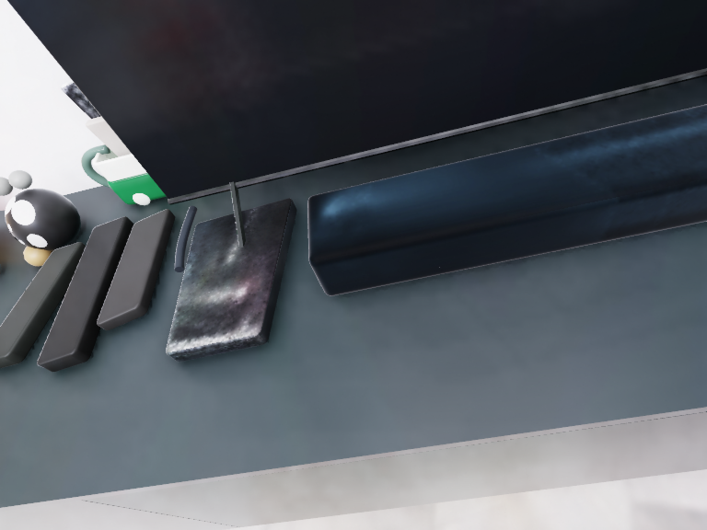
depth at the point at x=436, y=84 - 39.2cm
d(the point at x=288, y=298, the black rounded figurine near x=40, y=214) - 35.3cm
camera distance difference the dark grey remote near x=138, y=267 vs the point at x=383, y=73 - 9.7cm
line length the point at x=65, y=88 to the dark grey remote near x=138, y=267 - 22.8cm
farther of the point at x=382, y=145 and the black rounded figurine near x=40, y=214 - the black rounded figurine near x=40, y=214
